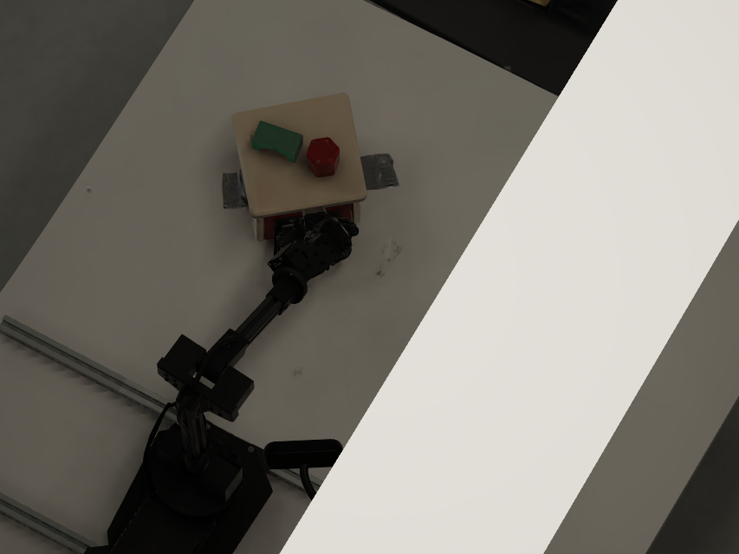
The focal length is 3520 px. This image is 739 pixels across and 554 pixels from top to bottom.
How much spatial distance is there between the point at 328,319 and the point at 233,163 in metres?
0.252

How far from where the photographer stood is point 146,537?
439.0 cm

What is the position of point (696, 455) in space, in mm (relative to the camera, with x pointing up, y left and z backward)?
(-228, -416, -4492)

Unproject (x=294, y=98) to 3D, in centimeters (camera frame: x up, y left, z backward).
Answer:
(23.6, 10.0, -465.9)

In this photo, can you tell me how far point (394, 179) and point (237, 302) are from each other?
266mm

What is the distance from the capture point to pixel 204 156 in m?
4.631

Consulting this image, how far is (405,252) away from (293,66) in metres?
0.302

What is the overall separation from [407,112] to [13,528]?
75.9 cm

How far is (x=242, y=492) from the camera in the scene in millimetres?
4449

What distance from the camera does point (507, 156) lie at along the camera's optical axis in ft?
15.195

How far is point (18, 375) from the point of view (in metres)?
4.528

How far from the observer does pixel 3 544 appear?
4.452 m

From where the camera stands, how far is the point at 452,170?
4625mm

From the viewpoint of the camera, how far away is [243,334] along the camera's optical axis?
4.171 m
